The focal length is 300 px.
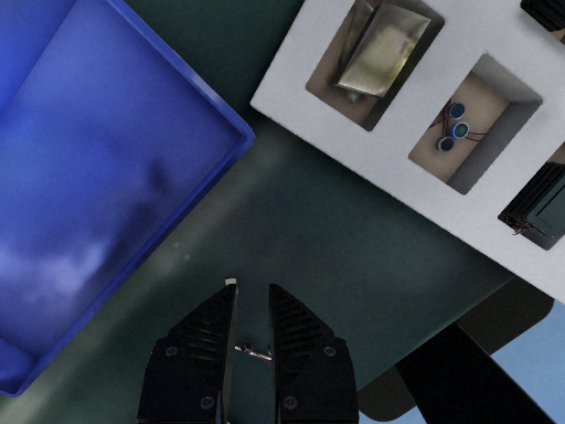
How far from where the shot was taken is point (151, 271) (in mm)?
201

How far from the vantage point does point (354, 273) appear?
0.704ft

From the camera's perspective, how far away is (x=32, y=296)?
19.5 centimetres

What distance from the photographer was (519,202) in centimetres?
18.8

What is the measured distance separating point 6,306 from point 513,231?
33.8 centimetres

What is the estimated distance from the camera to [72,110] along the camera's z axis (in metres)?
0.164

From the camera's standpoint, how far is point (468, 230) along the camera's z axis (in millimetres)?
183

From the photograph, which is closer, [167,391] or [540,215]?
[167,391]

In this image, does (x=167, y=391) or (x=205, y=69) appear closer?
(x=167, y=391)

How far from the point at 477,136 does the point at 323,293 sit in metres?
0.138

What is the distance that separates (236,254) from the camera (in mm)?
203

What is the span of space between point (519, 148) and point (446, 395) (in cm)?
49.8

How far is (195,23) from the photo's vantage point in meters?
0.161

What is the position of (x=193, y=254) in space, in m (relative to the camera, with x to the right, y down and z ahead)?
(-0.062, 0.029, 0.200)

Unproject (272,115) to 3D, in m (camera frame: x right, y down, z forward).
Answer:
(-0.006, -0.049, 0.154)

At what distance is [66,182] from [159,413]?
0.154 m

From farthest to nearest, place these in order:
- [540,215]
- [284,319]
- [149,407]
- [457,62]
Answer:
[540,215] → [457,62] → [284,319] → [149,407]

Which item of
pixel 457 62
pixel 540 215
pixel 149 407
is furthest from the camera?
pixel 540 215

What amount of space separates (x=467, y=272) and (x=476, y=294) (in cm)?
2.1

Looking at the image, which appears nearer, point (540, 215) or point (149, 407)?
point (149, 407)

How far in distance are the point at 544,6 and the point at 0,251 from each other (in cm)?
34.0

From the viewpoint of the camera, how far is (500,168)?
17.4 centimetres

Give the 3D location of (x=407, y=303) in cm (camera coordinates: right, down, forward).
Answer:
(9.1, 6.8, 22.6)
